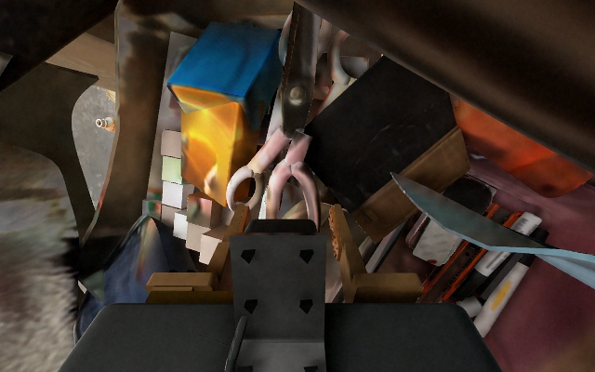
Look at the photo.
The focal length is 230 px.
depth of the light blue strip near [493, 237]
A: 8.4 cm
B: 2.4 cm
C: 4.5 cm
D: 15.7 cm
-> C
depth from camera for the pink-handled scissors near [292, 88]
A: 8.6 cm
B: 14.3 cm
-> B
does the spot at [91, 0] sit further than 30 cm away from the lens
A: No
B: Yes
-> A
